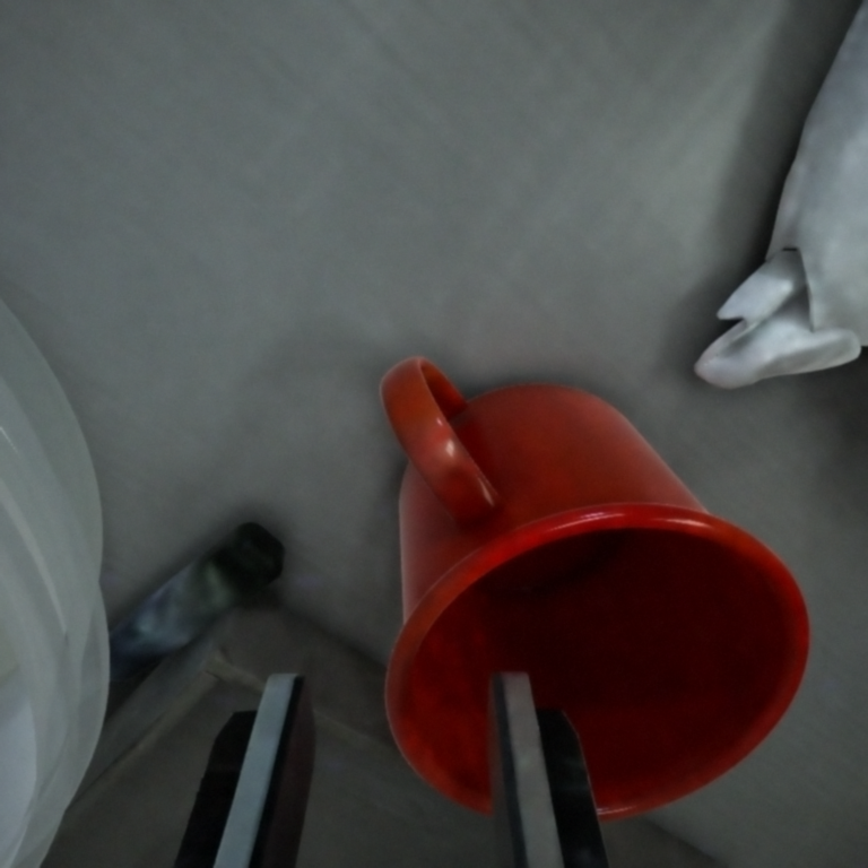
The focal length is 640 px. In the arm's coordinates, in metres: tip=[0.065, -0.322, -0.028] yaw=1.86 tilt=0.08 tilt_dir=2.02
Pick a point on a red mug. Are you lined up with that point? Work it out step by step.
Red mug: at (579, 571)
Going straight down, the gripper lands at: (403, 669)
Offset right in the image ≈ 0.063 m
Offset up in the image ≈ -0.041 m (measured in the arm's xy plane; from this camera angle, the point appears above the landing spot)
Image right, in the arm's axes = (cos(yaw), sin(yaw)) = (cos(1.86), sin(1.86)) = (-0.285, 0.958)
Image up, in the arm's axes = (-sin(yaw), cos(yaw)) = (-0.958, -0.285)
Move = offset right × image right + offset up × image up = 0.063 × (-0.285, 0.958) + (-0.041) × (-0.958, -0.285) = (0.021, 0.072) m
Target = tip + move = (0.065, -0.322) + (0.021, 0.072) = (0.086, -0.250) m
Distance to move = √(0.021² + 0.072²) = 0.075 m
Lined up (within 0.02 m)? 0.075 ≥ 0.02, so no
